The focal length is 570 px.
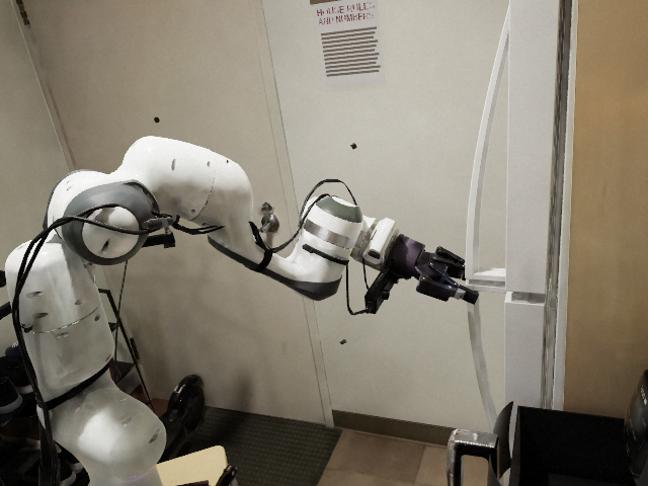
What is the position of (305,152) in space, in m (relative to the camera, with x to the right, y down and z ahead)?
(-0.063, -0.303, 1.910)

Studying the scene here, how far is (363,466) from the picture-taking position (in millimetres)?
2207

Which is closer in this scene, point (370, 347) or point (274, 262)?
point (274, 262)

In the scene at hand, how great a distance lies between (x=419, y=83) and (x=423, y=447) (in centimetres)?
139.9

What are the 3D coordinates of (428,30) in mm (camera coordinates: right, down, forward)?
(295, -597, 1610)

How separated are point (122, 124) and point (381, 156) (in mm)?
1004

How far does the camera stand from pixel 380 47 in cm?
167.3

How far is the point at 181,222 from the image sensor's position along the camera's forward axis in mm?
2244

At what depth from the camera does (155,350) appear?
8.625 feet

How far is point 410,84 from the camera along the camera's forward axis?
1.692 m

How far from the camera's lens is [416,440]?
2284 mm

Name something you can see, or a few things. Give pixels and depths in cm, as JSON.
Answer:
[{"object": "freezer door", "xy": [528, 173], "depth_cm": 86.6}]

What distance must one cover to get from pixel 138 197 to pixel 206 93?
1322 mm

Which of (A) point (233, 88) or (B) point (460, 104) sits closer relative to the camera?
(B) point (460, 104)

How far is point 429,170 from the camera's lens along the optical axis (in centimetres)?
178.6

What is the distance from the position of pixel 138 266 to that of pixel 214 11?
3.698ft

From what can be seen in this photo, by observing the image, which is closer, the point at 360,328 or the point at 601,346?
the point at 601,346

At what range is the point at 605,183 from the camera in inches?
31.77
